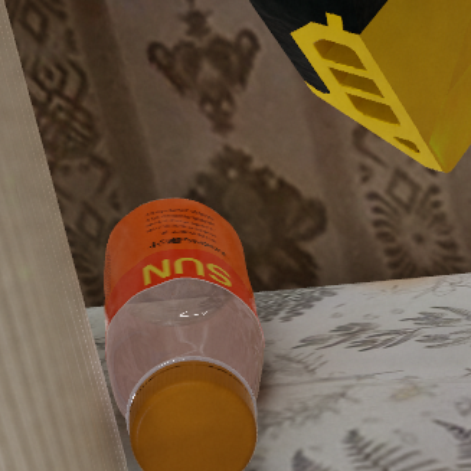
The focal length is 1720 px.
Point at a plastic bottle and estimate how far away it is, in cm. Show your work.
Pixel: (177, 254)
Edges: (105, 321), (254, 301)
Apparent size = sqrt((254 - 105)**2 + (321 - 301)**2) = 150 px
Physical size ~ 5.2 cm
Distance = focal length * physical size / apparent size = 1720 * 5.2 / 150 = 59.6 cm
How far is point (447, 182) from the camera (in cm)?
68.7
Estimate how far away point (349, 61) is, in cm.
35.3
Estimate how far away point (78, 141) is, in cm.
72.5
